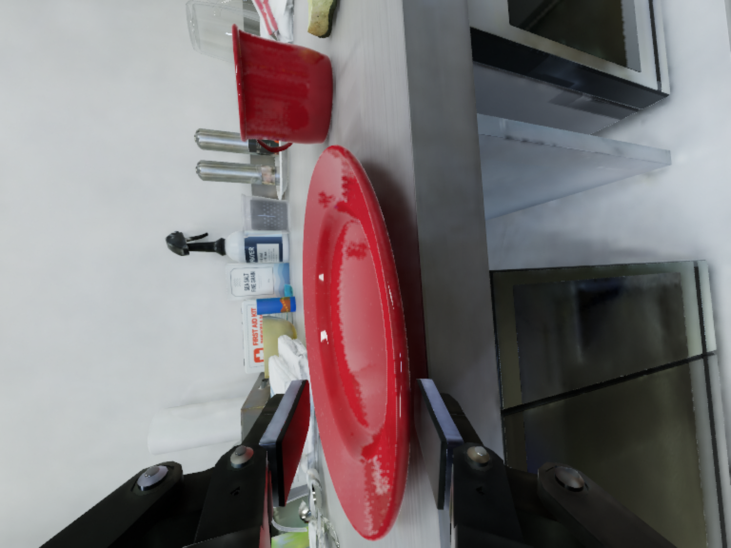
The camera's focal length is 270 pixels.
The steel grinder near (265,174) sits 74cm from the camera.
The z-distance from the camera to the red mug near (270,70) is 23cm.
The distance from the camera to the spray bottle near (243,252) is 73cm.
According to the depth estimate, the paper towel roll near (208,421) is 68cm from the camera.
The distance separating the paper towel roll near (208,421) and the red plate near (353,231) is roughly 73cm.
